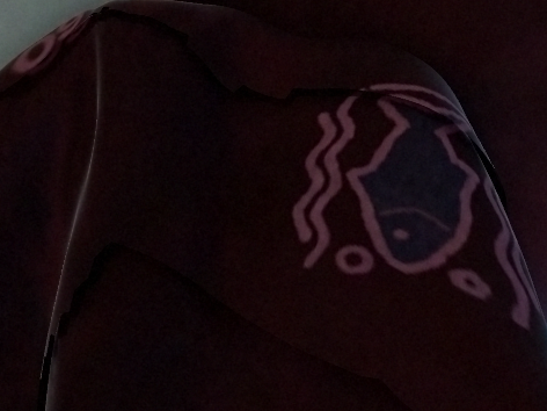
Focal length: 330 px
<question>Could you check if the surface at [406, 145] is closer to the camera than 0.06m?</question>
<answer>Nope.</answer>
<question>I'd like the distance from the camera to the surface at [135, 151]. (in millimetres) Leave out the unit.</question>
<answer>75</answer>
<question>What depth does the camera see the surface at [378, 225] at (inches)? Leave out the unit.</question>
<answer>2.9</answer>
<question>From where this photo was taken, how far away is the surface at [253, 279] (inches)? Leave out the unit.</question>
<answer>2.9</answer>
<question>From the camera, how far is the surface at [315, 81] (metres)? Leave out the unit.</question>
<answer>0.092</answer>
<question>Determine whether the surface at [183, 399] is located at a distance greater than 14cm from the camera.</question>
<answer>Nope.</answer>
